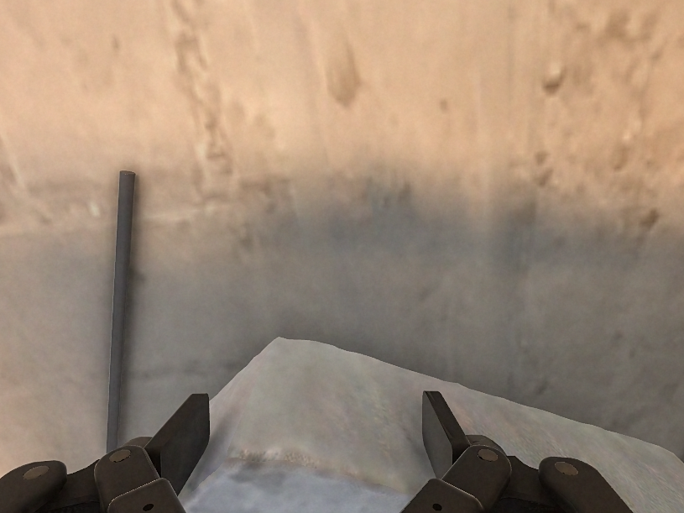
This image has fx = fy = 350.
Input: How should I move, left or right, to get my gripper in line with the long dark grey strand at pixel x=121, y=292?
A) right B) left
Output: B) left
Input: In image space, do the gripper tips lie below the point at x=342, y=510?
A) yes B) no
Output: B) no
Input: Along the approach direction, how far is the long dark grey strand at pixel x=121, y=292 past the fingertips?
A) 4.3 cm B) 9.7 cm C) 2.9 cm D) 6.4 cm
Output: A) 4.3 cm
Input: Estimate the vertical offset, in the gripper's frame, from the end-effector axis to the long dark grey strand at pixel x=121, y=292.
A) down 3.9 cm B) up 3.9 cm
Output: B) up 3.9 cm
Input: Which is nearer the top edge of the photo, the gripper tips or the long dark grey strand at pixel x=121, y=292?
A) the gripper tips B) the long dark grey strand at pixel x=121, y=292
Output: B) the long dark grey strand at pixel x=121, y=292
